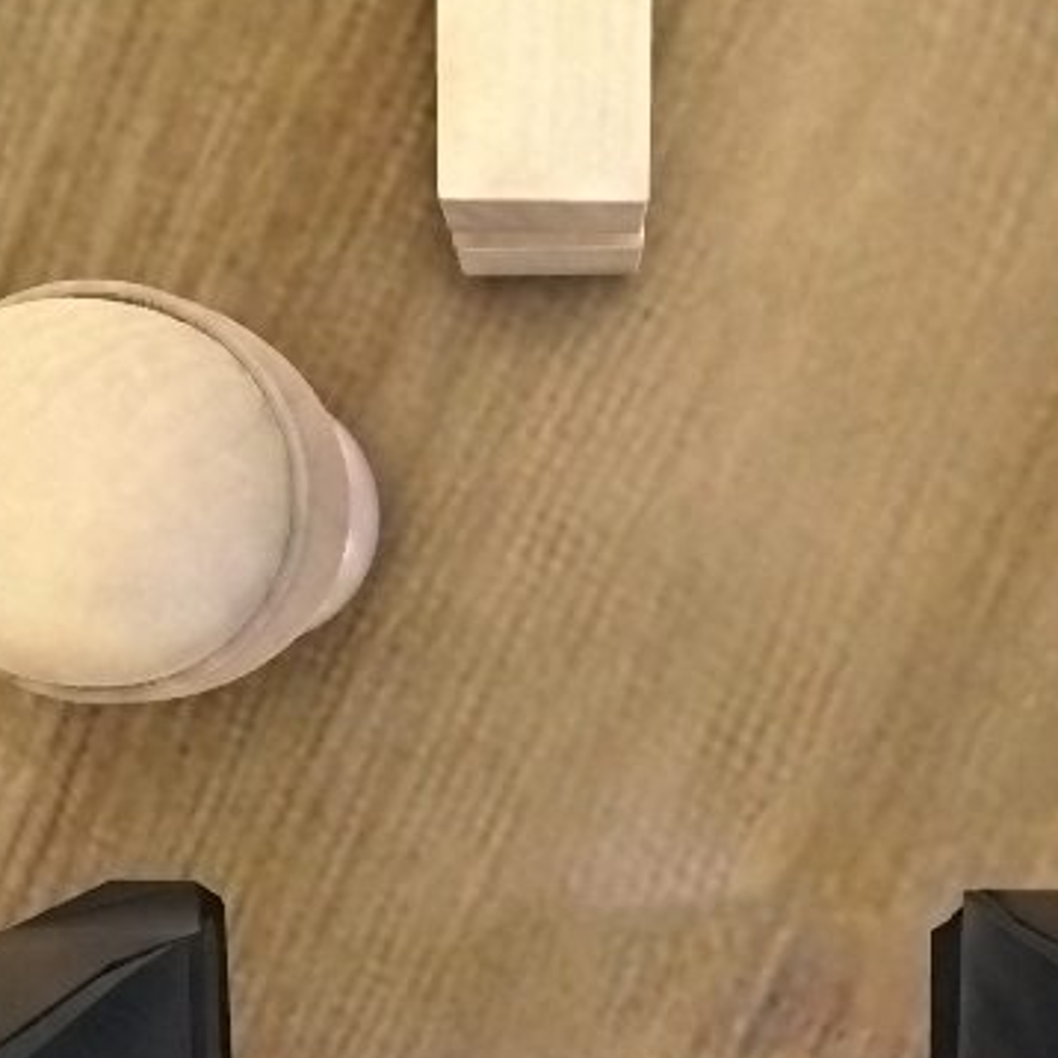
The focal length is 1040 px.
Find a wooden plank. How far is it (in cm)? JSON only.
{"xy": [530, 146], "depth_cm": 14.1}
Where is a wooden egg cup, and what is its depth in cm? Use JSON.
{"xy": [332, 474], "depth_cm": 12.5}
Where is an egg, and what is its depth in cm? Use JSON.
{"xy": [107, 441], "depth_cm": 9.7}
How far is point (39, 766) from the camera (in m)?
0.177
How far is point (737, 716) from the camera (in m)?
0.177
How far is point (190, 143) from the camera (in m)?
0.171
